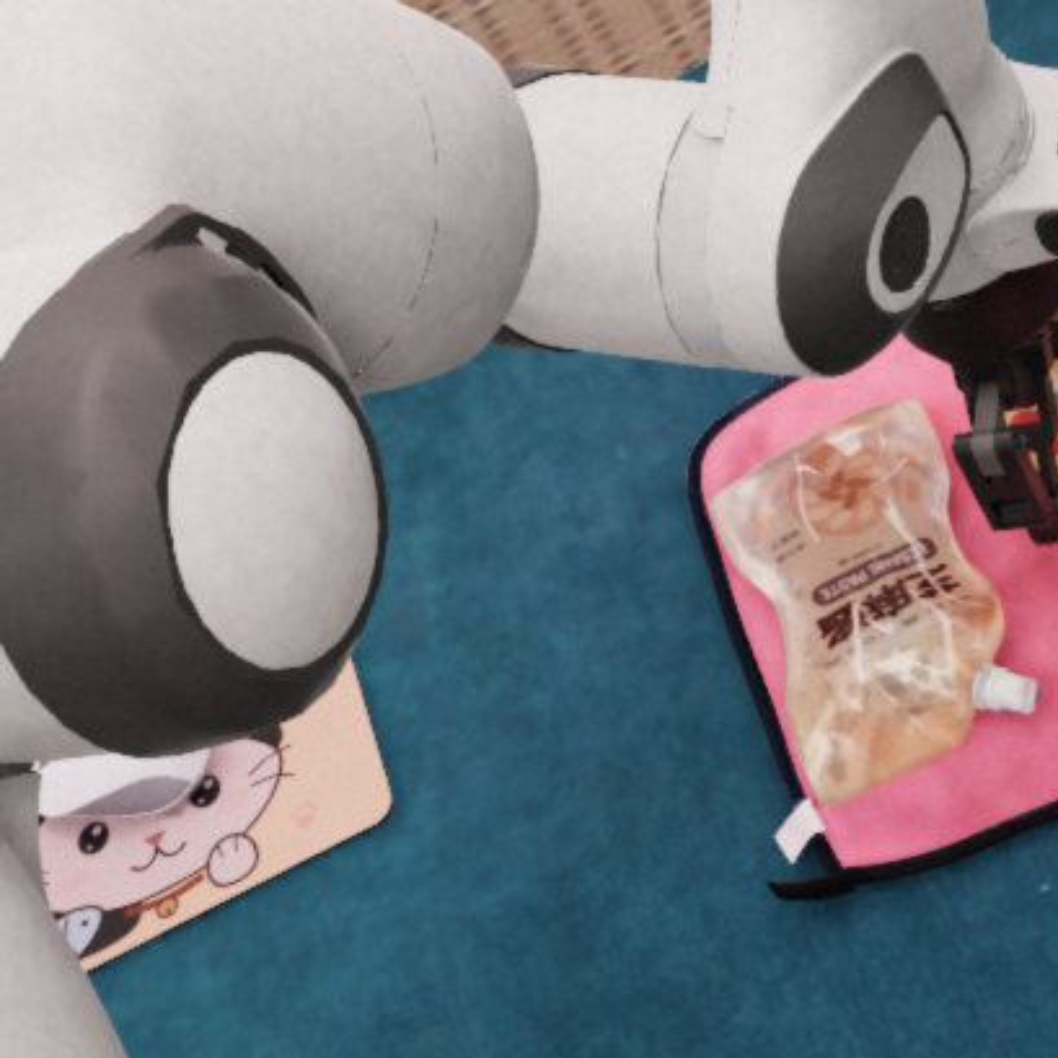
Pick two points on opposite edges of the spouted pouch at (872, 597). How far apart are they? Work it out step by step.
Real size ≈ 8.7 cm
Edge pixels: (784, 632), (967, 562)
Size in the image = √((967 - 784)² + (632 - 562)²) = 196 px
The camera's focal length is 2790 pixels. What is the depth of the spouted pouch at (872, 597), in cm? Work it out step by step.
Depth = focal length · real size / size in the image = 2790 · 8.7 / 196 = 123.8 cm
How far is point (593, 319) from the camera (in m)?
0.962
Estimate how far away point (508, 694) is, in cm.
130.7
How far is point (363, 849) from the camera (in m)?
1.294
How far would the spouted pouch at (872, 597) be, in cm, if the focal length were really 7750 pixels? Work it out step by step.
Depth = focal length · real size / size in the image = 7750 · 8.7 / 196 = 344.0 cm
